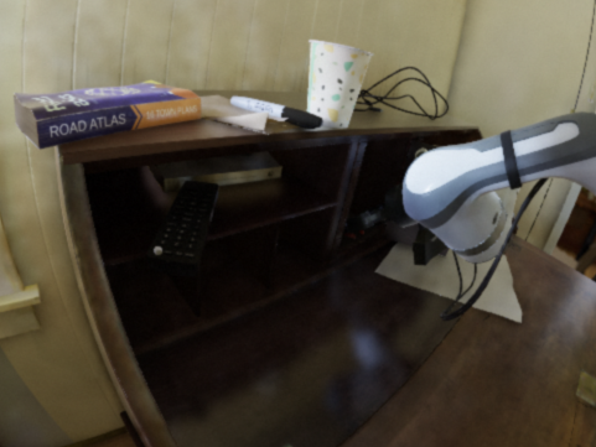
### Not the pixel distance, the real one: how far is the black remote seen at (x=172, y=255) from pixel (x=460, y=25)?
~143.1 cm.

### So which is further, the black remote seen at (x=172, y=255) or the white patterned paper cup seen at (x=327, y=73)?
The white patterned paper cup.

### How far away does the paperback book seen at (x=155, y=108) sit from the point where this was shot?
~29.5 cm.

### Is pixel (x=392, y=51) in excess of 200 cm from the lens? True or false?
False.

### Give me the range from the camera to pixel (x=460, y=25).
~109.5 cm.

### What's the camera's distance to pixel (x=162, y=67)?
~48.4 cm.

